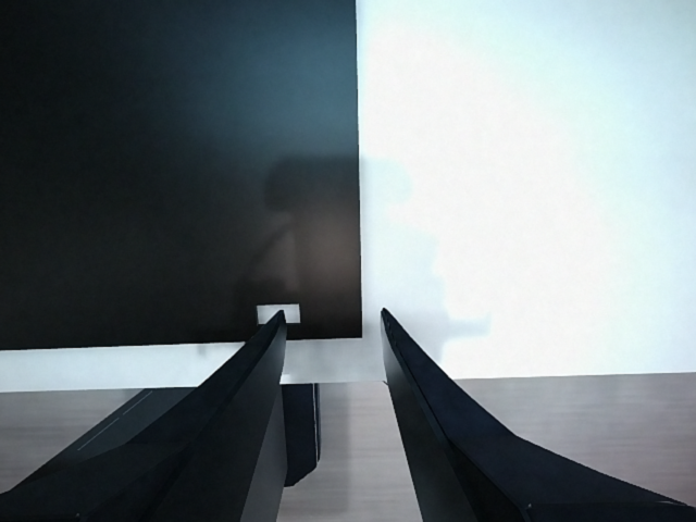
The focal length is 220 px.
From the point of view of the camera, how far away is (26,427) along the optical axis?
0.99m

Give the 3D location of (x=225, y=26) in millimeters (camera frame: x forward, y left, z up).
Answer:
(108, 59, 113)

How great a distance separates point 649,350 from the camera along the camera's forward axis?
0.478 ft

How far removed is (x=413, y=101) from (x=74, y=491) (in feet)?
0.55

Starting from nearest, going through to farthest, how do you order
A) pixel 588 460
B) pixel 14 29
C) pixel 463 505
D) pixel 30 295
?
pixel 463 505 < pixel 14 29 < pixel 30 295 < pixel 588 460

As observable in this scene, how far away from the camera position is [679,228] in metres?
0.13

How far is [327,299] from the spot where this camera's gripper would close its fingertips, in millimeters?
24

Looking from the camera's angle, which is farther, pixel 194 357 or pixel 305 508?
pixel 305 508

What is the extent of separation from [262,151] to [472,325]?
0.16 metres

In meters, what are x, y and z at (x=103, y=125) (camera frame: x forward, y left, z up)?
(0.114, 0.124, 0.069)

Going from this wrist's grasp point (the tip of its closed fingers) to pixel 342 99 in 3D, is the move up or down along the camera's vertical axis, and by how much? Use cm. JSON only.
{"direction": "up", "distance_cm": 11.1}

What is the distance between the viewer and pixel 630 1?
0.369 ft

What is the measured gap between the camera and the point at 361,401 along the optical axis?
998 millimetres

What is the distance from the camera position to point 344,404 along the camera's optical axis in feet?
3.27

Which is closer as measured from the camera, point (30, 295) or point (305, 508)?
point (30, 295)

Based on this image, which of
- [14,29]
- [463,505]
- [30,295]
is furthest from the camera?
[30,295]

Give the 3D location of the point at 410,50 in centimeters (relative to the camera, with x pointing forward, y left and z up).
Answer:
(11.4, -3.2, 10.7)

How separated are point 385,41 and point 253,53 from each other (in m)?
0.07

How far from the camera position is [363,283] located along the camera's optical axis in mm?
135

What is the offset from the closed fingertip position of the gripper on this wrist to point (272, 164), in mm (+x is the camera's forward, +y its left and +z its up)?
(10, 33, 80)

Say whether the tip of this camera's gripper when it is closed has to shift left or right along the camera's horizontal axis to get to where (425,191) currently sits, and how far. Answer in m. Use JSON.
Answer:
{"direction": "right", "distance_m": 0.050}

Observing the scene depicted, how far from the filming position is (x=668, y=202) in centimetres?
13.0

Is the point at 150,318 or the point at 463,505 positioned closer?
the point at 463,505

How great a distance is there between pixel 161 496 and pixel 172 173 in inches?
5.18

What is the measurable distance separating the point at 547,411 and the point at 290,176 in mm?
1495

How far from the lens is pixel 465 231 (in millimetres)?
130

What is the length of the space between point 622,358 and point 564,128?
0.15 meters
